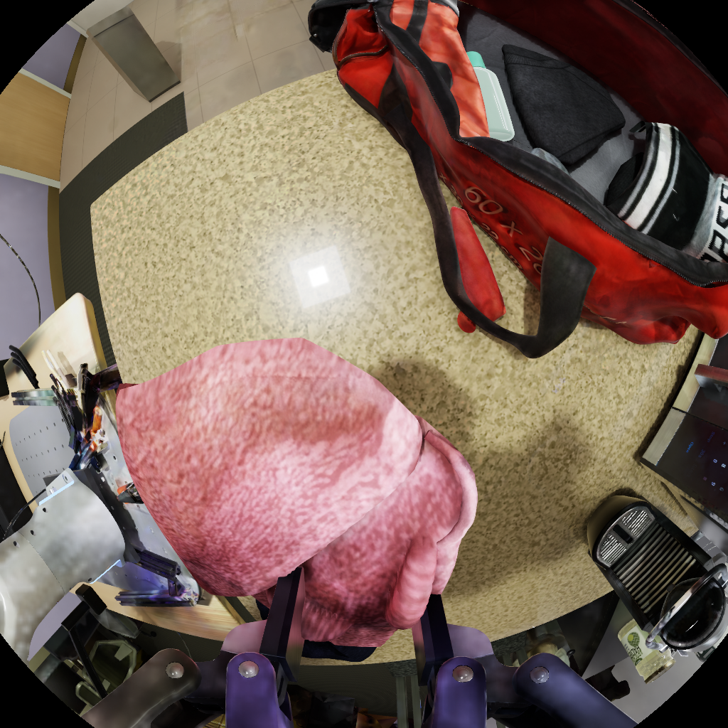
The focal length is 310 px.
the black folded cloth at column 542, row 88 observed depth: 19.1 cm
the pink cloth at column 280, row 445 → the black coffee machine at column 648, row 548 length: 44.2 cm
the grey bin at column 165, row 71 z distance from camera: 83.6 cm
